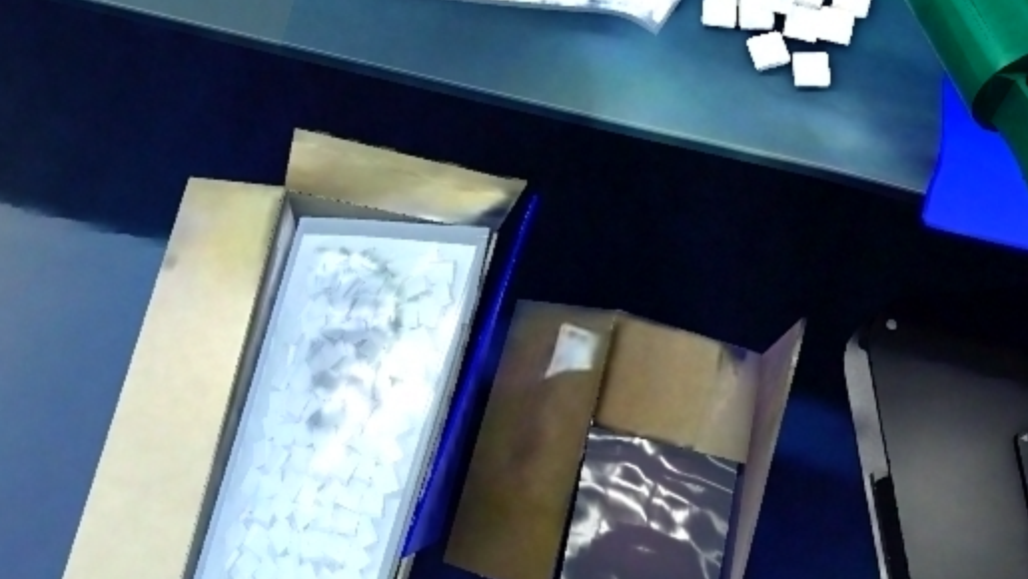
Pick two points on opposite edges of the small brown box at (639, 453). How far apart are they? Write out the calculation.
Real size: about 31.9 cm
Edge pixels: (485, 414), (766, 485)
Size in pixels = sqrt((766 - 485)^2 + (485 - 414)^2) = 290 px
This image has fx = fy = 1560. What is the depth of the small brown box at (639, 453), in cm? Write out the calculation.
Distance from the camera = focal length * real size / size in pixels = 1560 * 31.9 / 290 = 171.6 cm
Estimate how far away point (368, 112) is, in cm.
233.7
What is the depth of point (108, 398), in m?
2.20
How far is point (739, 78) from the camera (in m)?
1.55
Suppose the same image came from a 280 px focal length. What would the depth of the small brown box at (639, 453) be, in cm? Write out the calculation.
Distance from the camera = focal length * real size / size in pixels = 280 * 31.9 / 290 = 30.8 cm
